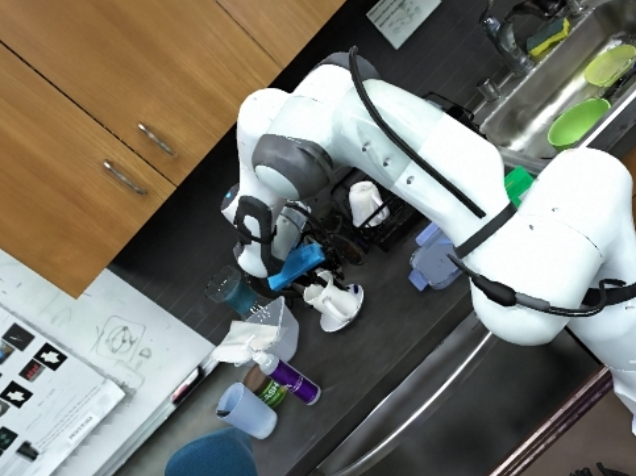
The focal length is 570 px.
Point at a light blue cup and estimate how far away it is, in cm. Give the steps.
Position in the image: (237, 399)
Edges: (222, 396), (275, 424)
Span in pixels = sqrt((275 - 222)^2 + (424 - 396)^2) = 60 px
Actual span: about 13.8 cm
Distance = focal length * actual span / span in pixels = 570 * 13.8 / 60 = 131.1 cm
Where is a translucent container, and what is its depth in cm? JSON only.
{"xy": [277, 310], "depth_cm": 154.0}
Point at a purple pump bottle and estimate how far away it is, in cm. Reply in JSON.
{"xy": [294, 384], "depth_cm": 122.7}
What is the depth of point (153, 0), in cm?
112.4
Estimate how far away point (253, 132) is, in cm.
79.2
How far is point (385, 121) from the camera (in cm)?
62.6
